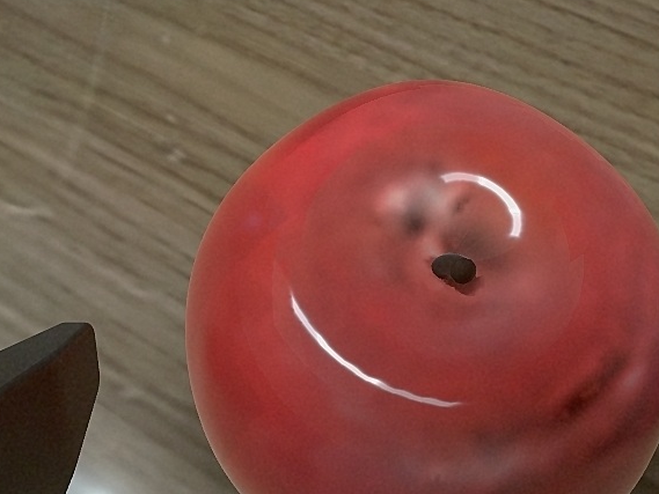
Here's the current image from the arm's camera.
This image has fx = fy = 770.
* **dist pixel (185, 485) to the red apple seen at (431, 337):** 8.2cm.
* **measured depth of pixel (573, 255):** 9.2cm.
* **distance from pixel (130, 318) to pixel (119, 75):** 6.3cm.
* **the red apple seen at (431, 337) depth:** 8.9cm.
